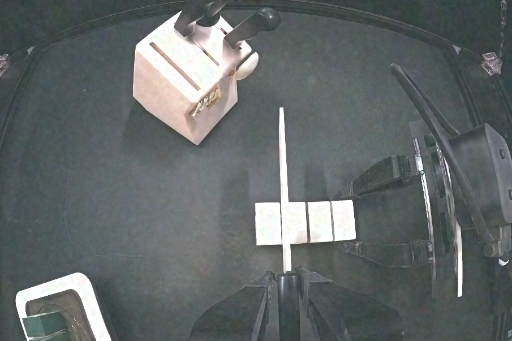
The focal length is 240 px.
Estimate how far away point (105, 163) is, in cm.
23.9
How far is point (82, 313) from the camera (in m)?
0.170
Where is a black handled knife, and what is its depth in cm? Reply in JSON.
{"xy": [291, 283], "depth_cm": 12.5}
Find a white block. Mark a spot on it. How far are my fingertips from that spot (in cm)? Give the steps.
Where the fingertips would meet: at (286, 275), depth ≈ 14.3 cm
White block: at (272, 216), depth ≈ 21.1 cm
Forward = object depth − fingertip depth = 21.1 − 14.3 = 6.8 cm
Right of the fingertips ≈ -1.0 cm
Down from the fingertips ≈ -3.1 cm
Total distance = √(forward² + right² + down²) = √(6.8² + (-1.0)² + (-3.1)²) = 7.5 cm
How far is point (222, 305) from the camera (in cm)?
8.6
